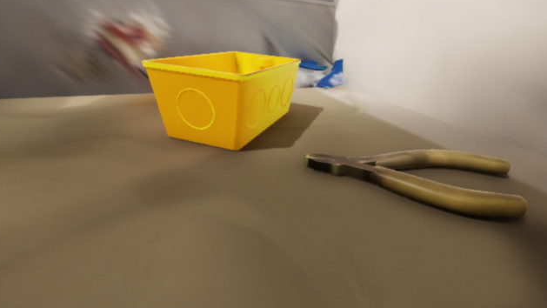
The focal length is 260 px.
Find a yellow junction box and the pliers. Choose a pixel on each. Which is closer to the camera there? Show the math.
Yellow junction box: pixel (255, 101), depth ~ 16.2 cm
Pliers: pixel (406, 184), depth ~ 12.7 cm
Compare the depths: 12.7 < 16.2
Closer to the camera: pliers
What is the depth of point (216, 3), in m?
0.32
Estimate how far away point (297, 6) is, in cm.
37.0
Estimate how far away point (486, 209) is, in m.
0.12
